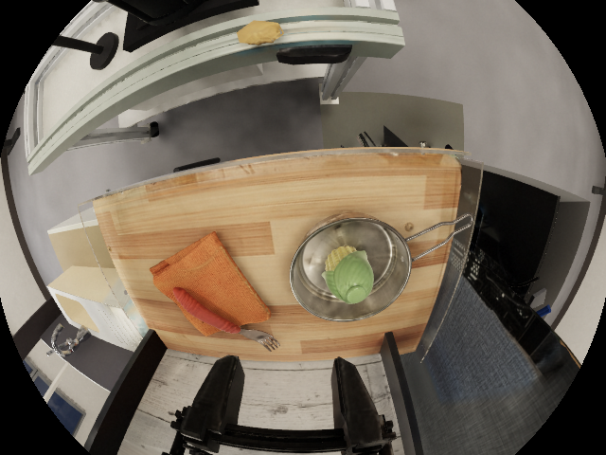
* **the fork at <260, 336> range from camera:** 0.221 metres
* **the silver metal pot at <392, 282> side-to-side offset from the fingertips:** right: 0.088 metres
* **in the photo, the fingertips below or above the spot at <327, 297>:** below
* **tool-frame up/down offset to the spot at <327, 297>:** down: 0.023 metres
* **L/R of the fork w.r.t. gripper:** left
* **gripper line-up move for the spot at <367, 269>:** right: 0.055 metres, up: 0.027 metres
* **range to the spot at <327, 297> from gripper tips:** 0.101 metres
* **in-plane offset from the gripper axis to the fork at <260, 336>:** left: 0.039 metres, down: 0.088 metres
